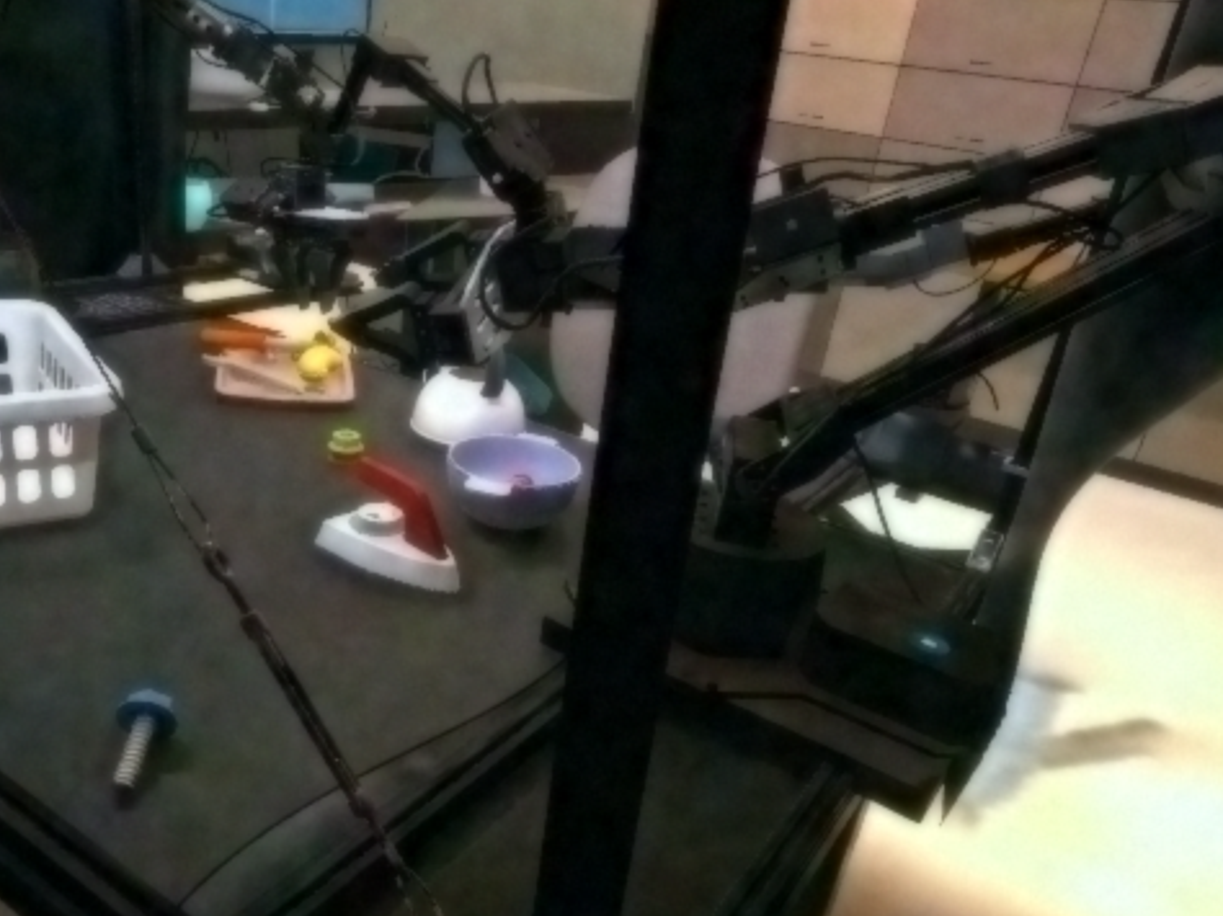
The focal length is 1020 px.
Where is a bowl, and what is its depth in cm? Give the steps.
Position in the image: (509, 509)
Opposite edges: (448, 481), (577, 481)
Size in pixels = 577 - 448 = 129 px
Physical size: about 10.9 cm
Depth = focal length * physical size / size in pixels = 1020 * 10.9 / 129 = 86.2 cm
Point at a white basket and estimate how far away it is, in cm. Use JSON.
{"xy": [16, 437], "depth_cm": 93.8}
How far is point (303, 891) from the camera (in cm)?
48.1
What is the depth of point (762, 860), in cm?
53.1
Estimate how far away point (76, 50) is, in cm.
130.3
